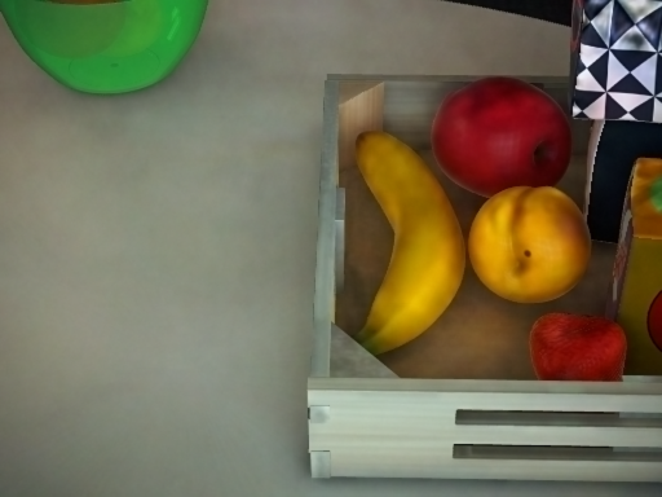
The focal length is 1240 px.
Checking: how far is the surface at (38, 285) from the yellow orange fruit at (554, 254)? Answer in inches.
About 10.9 in
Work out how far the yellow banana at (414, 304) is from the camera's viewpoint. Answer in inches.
About 23.9 in
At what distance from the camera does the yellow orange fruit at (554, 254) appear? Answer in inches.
About 24.2 in
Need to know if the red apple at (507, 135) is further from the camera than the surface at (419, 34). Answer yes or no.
No
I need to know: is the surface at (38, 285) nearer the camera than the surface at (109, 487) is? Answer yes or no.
No
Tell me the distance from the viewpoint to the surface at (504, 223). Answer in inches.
About 24.6 in
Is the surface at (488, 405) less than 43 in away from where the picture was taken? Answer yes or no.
Yes
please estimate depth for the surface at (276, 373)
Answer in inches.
About 24.4 in
